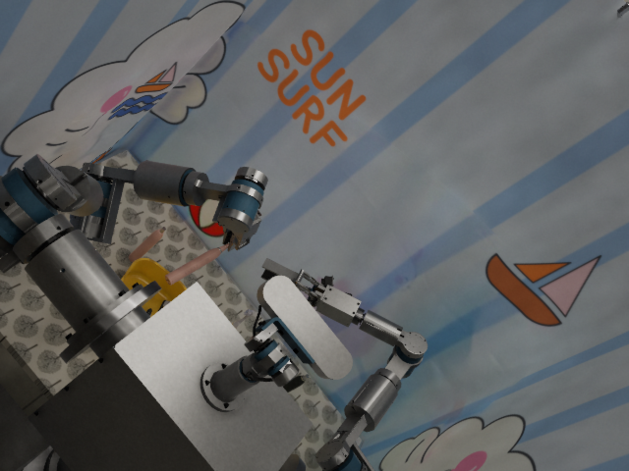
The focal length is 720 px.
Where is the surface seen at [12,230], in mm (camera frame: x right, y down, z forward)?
(-415, -7, 988)

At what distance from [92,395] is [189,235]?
0.967 meters

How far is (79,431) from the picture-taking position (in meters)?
1.016

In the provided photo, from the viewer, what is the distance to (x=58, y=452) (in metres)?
1.067

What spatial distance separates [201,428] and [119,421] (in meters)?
0.121

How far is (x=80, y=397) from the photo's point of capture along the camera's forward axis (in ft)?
3.215

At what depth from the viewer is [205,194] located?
128.7 cm

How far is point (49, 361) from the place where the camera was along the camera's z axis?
147.9cm

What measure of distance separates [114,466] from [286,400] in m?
0.257

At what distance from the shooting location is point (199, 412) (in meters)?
0.934

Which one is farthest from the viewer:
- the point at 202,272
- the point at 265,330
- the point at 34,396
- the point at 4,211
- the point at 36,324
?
the point at 34,396

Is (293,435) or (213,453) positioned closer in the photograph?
(213,453)

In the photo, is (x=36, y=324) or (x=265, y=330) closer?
(x=265, y=330)

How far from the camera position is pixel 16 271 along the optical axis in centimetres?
153.0

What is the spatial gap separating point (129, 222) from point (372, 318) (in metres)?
0.676

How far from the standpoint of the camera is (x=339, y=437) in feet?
4.584

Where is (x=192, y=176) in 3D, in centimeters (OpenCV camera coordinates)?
(-21.6, -10.5, 127.1)
